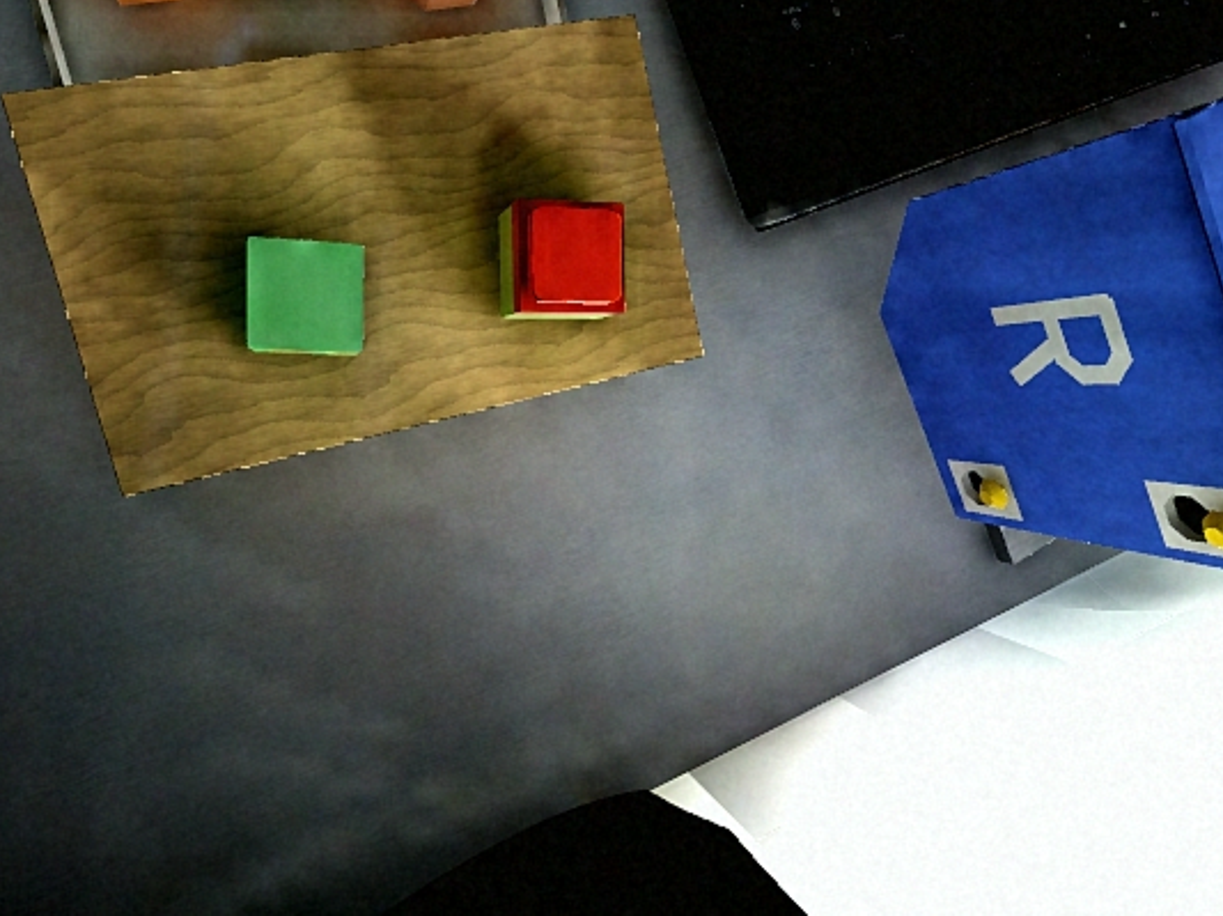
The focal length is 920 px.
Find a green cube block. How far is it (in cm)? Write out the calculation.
Position in the image: (315, 292)
Endpoints: (245, 296), (362, 296)
Apparent size = 362 - 245 = 117 px
Real size ≈ 3.0 cm
Depth = focal length * real size / apparent size = 920 * 3.0 / 117 = 23.6 cm
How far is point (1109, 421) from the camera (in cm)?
28.2
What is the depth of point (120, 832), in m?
0.332
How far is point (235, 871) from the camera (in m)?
0.346
